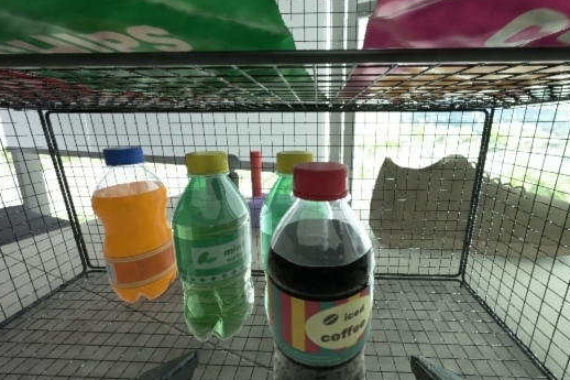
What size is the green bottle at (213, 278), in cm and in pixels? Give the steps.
Physical size ≈ 13.6 cm
Edge pixels: (208, 175), (217, 336)
Apparent size = sqrt((217 - 208)^2 + (336 - 175)^2) = 161 px
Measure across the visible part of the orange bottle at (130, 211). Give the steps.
Physical size ≈ 13.6 cm
Edge pixels: (125, 165), (140, 295)
Apparent size = sqrt((140 - 125)^2 + (295 - 165)^2) = 131 px
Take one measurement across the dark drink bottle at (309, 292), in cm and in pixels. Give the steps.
Physical size ≈ 5.7 cm
Edge pixels: (267, 292), (372, 292)
Apparent size = 372 - 267 = 105 px
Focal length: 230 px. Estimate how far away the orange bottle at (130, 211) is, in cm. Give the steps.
Distance from the camera = focal length * physical size / apparent size = 230 * 13.6 / 131 = 23.9 cm
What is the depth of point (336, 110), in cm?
24.2
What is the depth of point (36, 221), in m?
0.954
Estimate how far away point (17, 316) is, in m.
0.229
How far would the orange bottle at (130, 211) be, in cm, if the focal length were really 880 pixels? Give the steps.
Distance from the camera = focal length * physical size / apparent size = 880 * 13.6 / 131 = 91.4 cm
